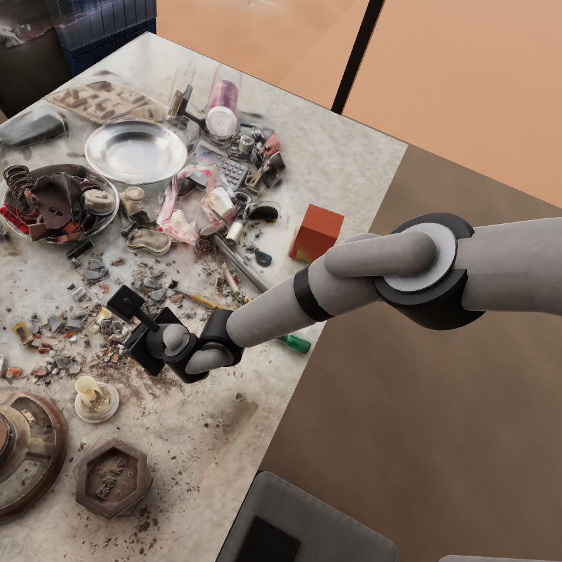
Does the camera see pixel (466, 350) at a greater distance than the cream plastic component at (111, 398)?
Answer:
Yes.
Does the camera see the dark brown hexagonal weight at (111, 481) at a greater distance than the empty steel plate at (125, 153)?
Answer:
No.
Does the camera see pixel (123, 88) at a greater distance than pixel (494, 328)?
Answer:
No.
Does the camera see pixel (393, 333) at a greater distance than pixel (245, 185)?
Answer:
Yes.
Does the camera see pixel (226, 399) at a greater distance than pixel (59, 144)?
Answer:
No.
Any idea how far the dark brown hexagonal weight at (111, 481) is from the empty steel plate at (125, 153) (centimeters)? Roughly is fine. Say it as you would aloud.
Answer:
Seventy-eight centimetres.
